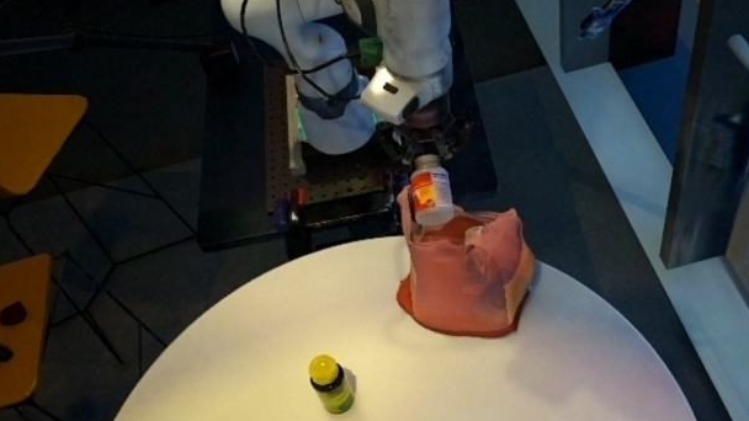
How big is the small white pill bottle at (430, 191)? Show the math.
Real span ≈ 9.3 cm
Edges: (427, 162), (435, 225)
Apparent span = sqrt((435 - 427)^2 + (225 - 162)^2) = 64 px
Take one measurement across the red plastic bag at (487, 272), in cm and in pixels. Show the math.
Real span ≈ 19.4 cm
Edges: (410, 255), (530, 283)
Apparent span = sqrt((530 - 410)^2 + (283 - 255)^2) = 123 px
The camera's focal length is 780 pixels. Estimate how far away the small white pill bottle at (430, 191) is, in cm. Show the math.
Depth = focal length * real span / apparent span = 780 * 9.3 / 64 = 113.3 cm
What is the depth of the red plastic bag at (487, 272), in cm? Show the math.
Depth = focal length * real span / apparent span = 780 * 19.4 / 123 = 123.0 cm
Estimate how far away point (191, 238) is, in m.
2.837
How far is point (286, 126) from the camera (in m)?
1.676
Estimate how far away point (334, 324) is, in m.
1.278
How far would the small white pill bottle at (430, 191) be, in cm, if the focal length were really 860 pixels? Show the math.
Depth = focal length * real span / apparent span = 860 * 9.3 / 64 = 125.0 cm
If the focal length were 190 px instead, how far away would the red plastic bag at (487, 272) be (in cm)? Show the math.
Depth = focal length * real span / apparent span = 190 * 19.4 / 123 = 30.0 cm
